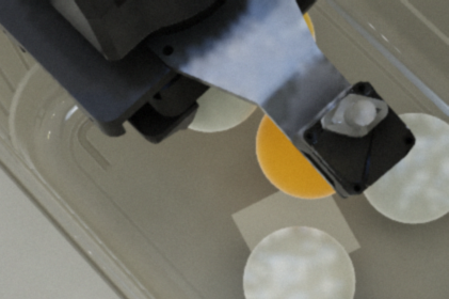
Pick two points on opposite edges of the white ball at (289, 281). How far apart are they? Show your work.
Physical size ≈ 4.0 cm
Opposite edges: (243, 281), (354, 281)
Apparent size = 354 - 243 = 111 px
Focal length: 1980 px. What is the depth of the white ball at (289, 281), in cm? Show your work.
Distance = focal length * physical size / apparent size = 1980 * 4.0 / 111 = 71.4 cm
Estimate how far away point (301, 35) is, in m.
0.609
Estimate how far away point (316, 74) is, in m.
0.605
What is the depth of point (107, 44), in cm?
59.2
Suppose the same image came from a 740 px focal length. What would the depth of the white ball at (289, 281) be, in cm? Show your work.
Distance = focal length * physical size / apparent size = 740 * 4.0 / 111 = 26.7 cm
